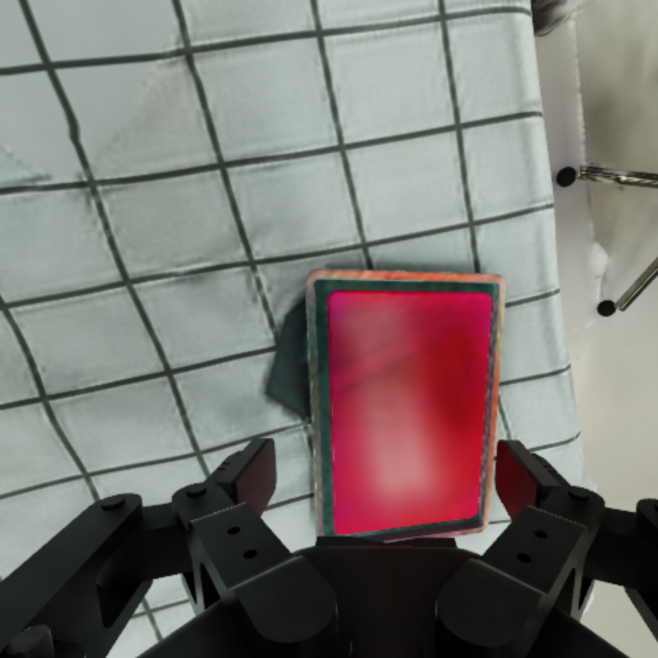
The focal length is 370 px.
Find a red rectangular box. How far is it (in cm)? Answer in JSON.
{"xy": [403, 381], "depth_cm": 16.1}
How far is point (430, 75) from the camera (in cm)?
14.6
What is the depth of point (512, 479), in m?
0.125
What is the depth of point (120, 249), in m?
0.141
